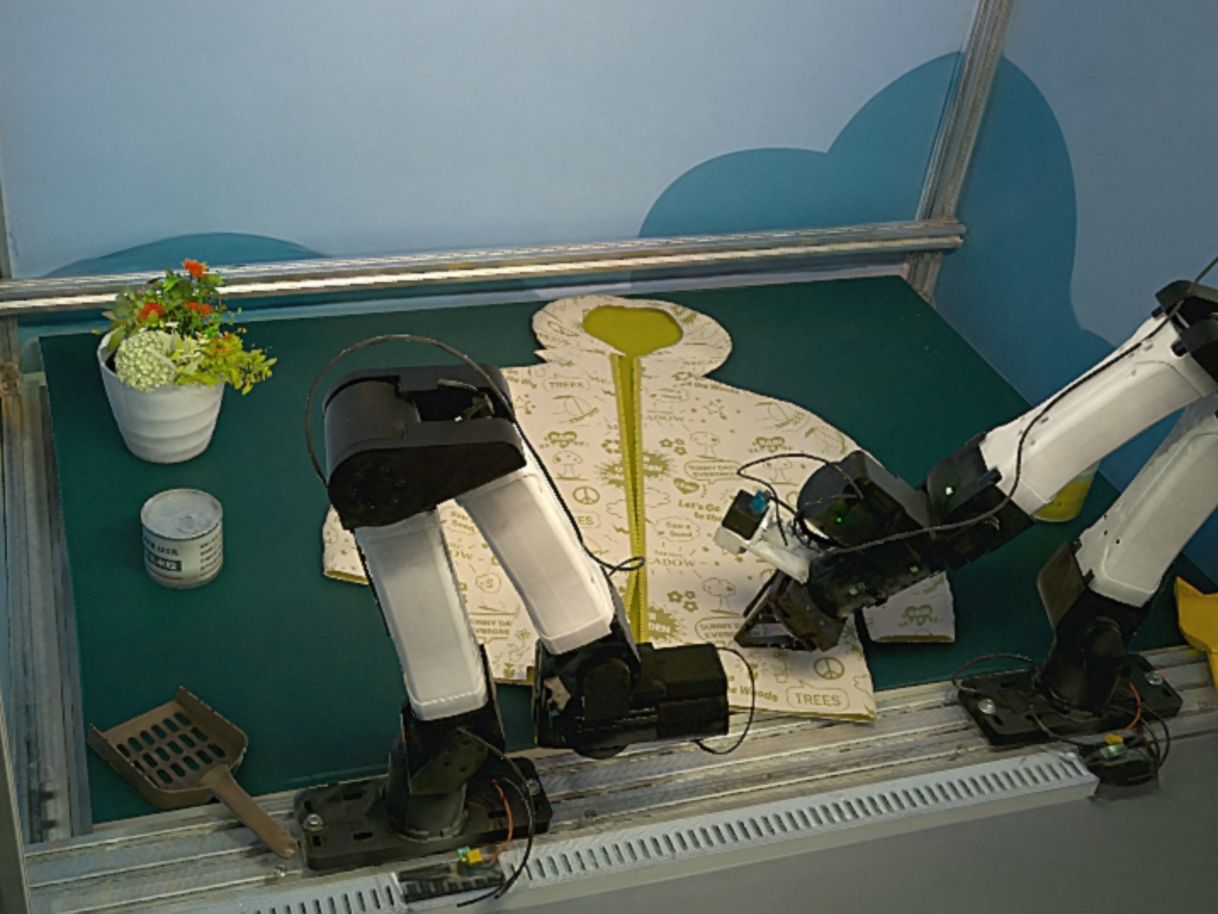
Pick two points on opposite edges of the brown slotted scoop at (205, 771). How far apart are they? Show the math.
True size ≈ 7.9 cm
Opposite edges: (180, 806), (238, 728)
Size in the image = √((238 - 180)² + (806 - 728)²) = 97 px
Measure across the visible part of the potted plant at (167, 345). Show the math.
True size ≈ 16.7 cm
Opposite edges: (134, 290), (215, 424)
Size in the image = √((215 - 134)² + (424 - 290)²) = 157 px
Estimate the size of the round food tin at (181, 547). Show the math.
True size ≈ 9.7 cm
Opposite edges: (181, 489), (181, 589)
Size in the image = 589 - 489 = 100 px
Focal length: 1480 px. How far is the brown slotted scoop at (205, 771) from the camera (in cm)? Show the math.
Distance = focal length · true size / size in the image = 1480 · 7.9 / 97 = 120.5 cm
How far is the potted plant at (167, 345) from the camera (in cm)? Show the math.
Distance = focal length · true size / size in the image = 1480 · 16.7 / 157 = 157.4 cm
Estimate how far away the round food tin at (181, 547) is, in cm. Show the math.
Distance = focal length · true size / size in the image = 1480 · 9.7 / 100 = 143.6 cm
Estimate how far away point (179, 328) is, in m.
1.48
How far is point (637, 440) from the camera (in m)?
1.63
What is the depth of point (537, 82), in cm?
173.2
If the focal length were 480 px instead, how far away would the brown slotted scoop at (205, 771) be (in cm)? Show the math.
Distance = focal length · true size / size in the image = 480 · 7.9 / 97 = 39.1 cm
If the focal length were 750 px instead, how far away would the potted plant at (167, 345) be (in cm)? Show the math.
Distance = focal length · true size / size in the image = 750 · 16.7 / 157 = 79.8 cm
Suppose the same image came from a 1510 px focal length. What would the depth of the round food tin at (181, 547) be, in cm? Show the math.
Distance = focal length · true size / size in the image = 1510 · 9.7 / 100 = 146.5 cm
